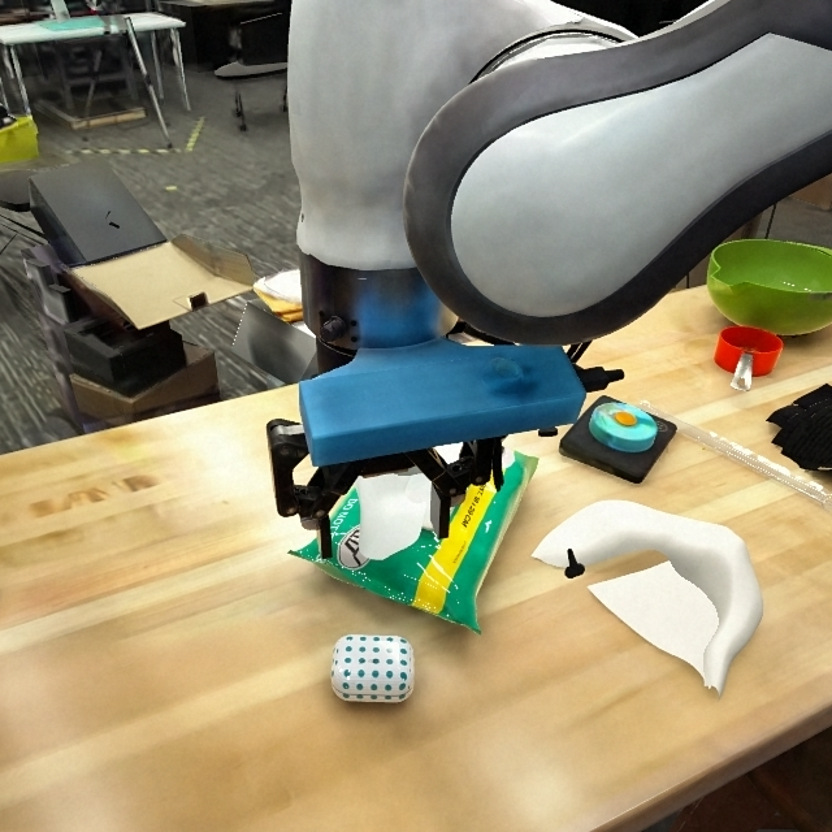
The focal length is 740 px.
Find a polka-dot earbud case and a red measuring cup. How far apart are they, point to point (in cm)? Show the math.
Polka-dot earbud case: at (390, 661), depth: about 53.9 cm
Red measuring cup: at (745, 363), depth: about 88.9 cm
Gap across the image: about 50.7 cm
Depth gap = 88.9 - 53.9 = 35.0 cm
Total distance = sqrt(gap across the image^2 + depth gap^2) = sqrt(50.7^2 + 35.0^2) = 61.6 cm
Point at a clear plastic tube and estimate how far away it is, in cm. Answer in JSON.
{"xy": [802, 489], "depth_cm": 73.1}
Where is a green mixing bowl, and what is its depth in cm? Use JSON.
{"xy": [811, 293], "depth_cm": 92.2}
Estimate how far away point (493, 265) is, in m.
0.243
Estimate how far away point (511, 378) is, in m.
0.347
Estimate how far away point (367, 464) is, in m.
0.459
